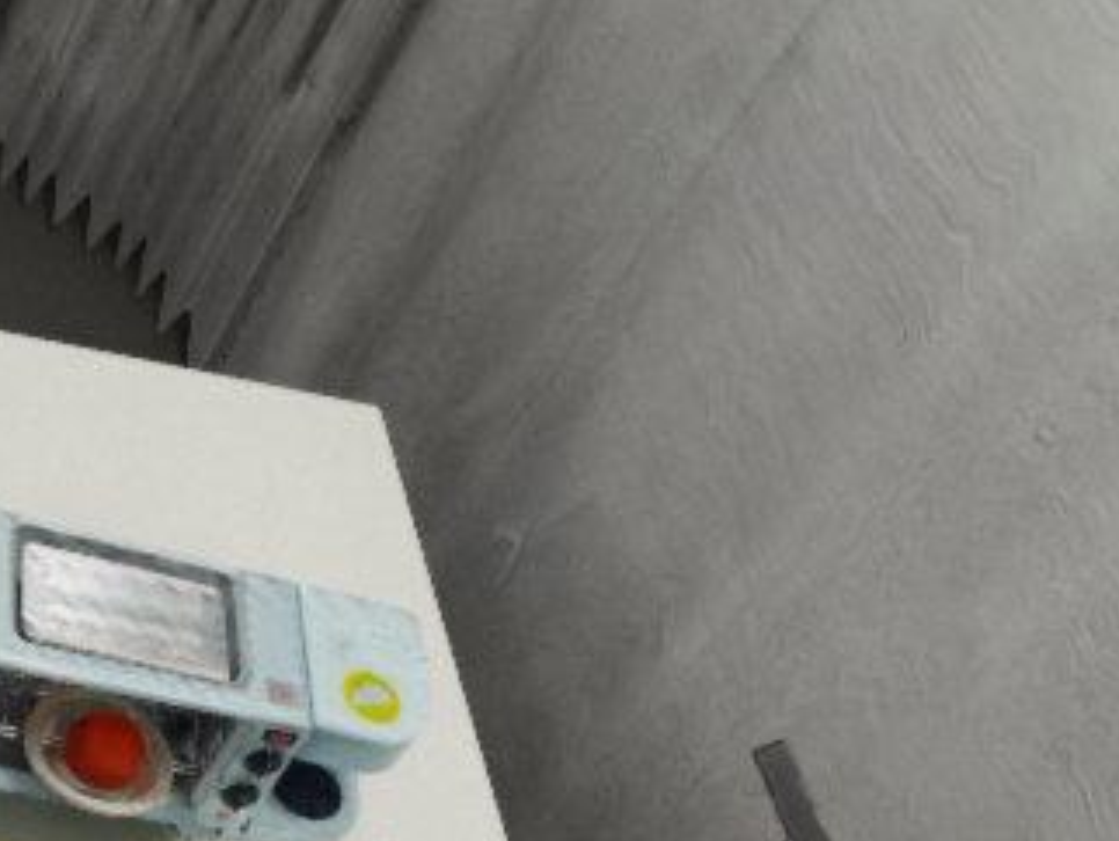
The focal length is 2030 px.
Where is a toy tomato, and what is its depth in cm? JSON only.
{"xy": [116, 738], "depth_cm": 187.4}
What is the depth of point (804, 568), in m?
2.172
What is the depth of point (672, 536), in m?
2.394
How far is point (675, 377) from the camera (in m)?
2.402
